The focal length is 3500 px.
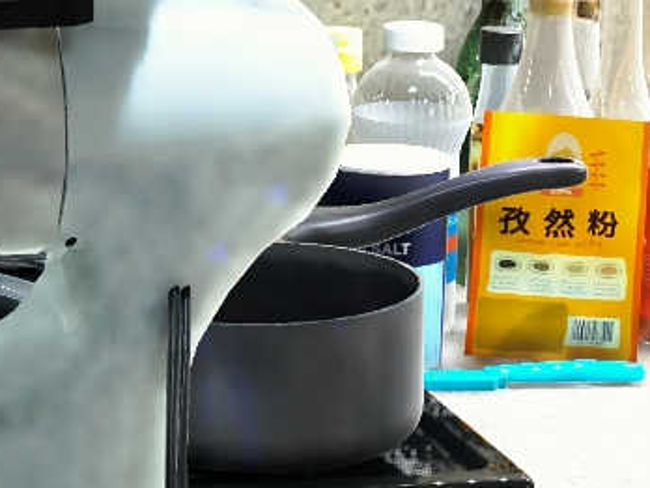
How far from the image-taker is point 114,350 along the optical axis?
139.6 cm

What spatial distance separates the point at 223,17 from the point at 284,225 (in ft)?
0.296

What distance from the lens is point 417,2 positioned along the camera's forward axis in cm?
252.9

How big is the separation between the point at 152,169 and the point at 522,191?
0.844 m

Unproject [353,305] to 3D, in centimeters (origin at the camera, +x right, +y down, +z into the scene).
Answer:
(1.6, 3.5, 198.5)

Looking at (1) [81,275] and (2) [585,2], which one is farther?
(2) [585,2]

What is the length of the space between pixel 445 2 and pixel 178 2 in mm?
1141

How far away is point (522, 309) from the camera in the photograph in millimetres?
2329

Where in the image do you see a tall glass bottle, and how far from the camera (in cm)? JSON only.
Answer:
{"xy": [551, 21], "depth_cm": 233.9}

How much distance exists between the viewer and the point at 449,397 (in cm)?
224.4

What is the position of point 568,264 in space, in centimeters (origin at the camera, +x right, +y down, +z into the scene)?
(16.2, 1.4, 232.4)

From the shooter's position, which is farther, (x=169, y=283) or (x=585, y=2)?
(x=585, y=2)

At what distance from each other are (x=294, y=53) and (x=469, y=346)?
3.110 feet

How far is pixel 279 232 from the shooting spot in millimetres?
1434

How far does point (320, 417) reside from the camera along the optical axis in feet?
6.034

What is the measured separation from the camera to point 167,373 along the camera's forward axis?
1376 millimetres

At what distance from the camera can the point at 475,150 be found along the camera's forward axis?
8.002 feet
